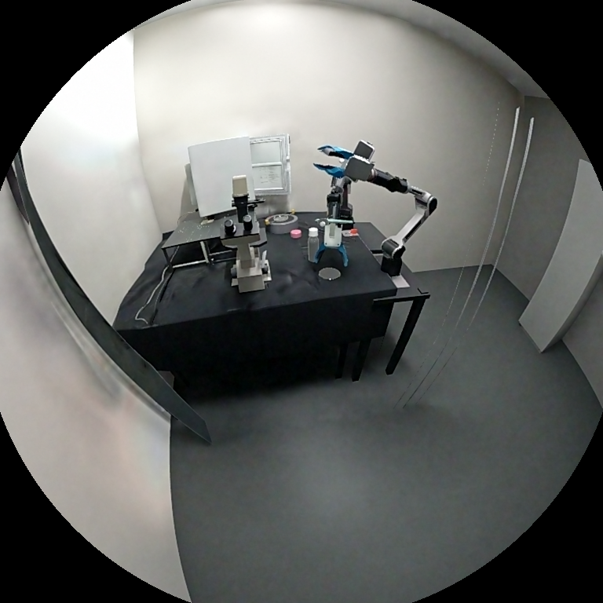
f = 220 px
Please report the distance between the lens and the beige microscope at (x=244, y=273). In cm, please. A rough figure will do.
=> Approximately 84 centimetres.
Please report the distance between the lens and the white incubator at (x=261, y=166). In cm, please. A rough figure will do.
=> Approximately 130 centimetres.
Please report the distance between the lens and the point at (x=392, y=416). In cm, please. A rough figure will do.
=> Approximately 112 centimetres.
